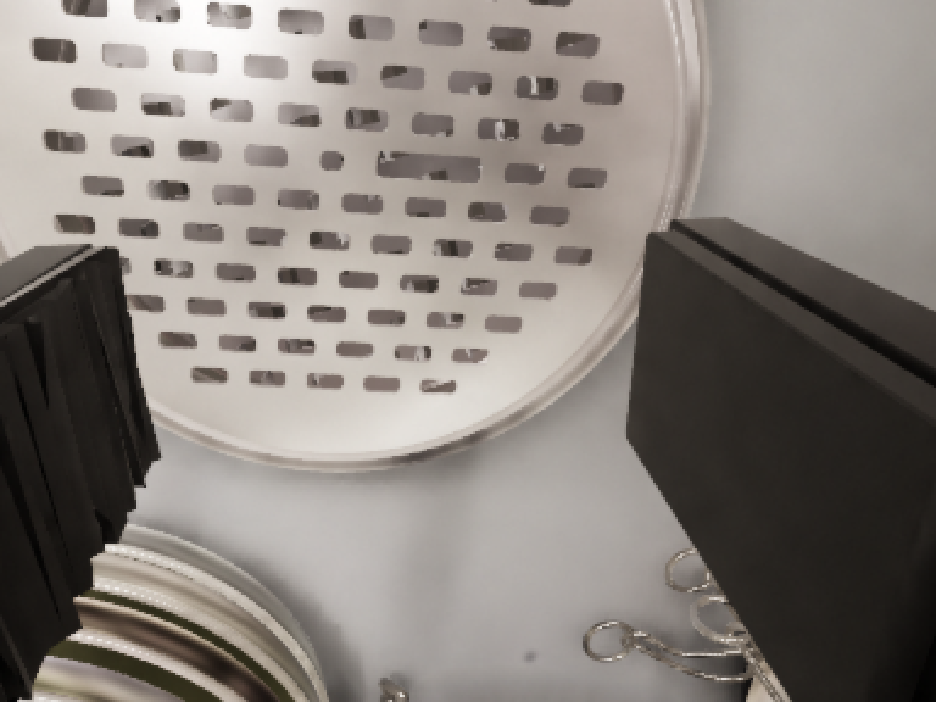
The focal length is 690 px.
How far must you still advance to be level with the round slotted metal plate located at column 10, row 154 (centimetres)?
Still 5.7 centimetres.
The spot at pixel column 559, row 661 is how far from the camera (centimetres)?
21.3 centimetres or so.
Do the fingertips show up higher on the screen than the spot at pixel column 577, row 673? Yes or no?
Yes.
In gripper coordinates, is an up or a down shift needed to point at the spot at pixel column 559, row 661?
Move down.
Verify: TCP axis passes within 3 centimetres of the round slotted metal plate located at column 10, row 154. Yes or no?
No.
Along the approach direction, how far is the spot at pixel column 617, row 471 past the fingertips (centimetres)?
8.0 centimetres from the fingertips.
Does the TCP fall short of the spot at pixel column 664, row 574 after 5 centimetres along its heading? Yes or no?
Yes.
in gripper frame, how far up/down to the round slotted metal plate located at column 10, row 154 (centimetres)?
The gripper should go 1.6 centimetres up.
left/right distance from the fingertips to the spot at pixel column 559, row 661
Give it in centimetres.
Just about 5.2 centimetres right.
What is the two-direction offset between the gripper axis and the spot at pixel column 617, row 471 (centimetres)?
Move 6.2 centimetres right and 7.1 centimetres down.
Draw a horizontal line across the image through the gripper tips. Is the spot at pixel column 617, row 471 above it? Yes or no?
No.
